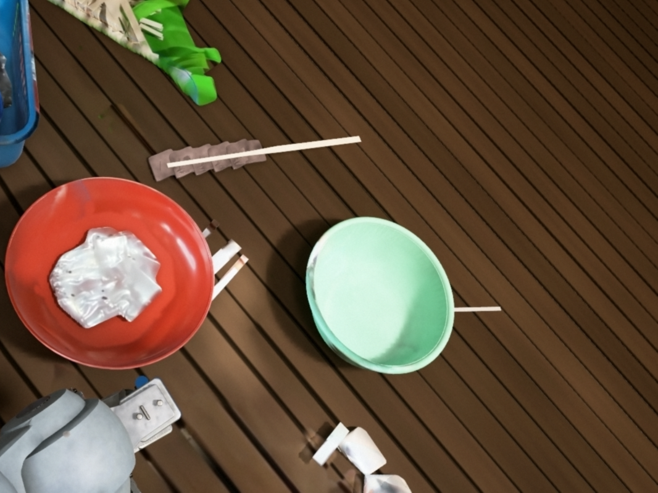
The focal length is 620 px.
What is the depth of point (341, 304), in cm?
109.4
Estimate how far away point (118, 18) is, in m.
1.139
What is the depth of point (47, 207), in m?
0.911
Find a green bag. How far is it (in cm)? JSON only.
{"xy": [184, 70], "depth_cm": 116.2}
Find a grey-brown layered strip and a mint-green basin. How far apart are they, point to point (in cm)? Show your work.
Grey-brown layered strip: at (238, 155), depth ≈ 113.9 cm
Mint-green basin: at (369, 274), depth ≈ 113.8 cm
Offset across the image ≈ 32.2 cm
Depth offset = 113.9 - 113.8 = 0.1 cm
Straight-line distance = sqrt(offset across the image^2 + depth offset^2) = sqrt(32.2^2 + 0.1^2) = 32.2 cm
